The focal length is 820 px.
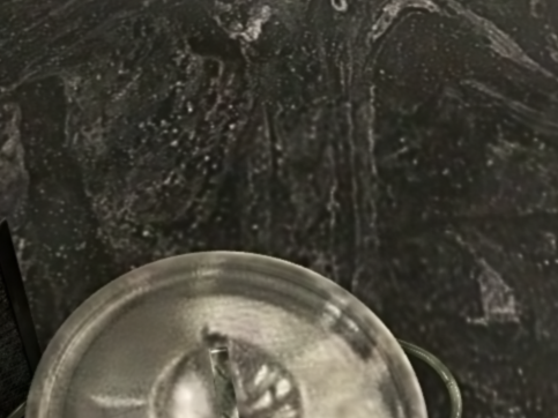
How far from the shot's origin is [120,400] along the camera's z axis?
0.812ft

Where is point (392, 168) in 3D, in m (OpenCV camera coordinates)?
(0.053, -0.019, 0.402)

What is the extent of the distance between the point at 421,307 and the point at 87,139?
17.8cm

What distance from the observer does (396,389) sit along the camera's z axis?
0.261 meters

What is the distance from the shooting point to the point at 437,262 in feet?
1.203

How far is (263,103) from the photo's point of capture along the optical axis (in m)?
0.424

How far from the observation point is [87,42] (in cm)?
44.6

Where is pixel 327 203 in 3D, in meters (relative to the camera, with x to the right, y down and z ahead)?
(0.022, -0.002, 0.383)

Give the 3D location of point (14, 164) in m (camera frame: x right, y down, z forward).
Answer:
(-0.127, -0.022, 0.383)

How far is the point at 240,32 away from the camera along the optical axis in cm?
46.0

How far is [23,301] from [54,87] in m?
0.197

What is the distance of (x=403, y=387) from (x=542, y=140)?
206 mm

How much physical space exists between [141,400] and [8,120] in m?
0.209

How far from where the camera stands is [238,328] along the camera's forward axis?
0.267m

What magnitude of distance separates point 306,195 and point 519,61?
156 mm

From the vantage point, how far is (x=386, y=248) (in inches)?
14.53

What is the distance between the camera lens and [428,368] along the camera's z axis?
1.087ft
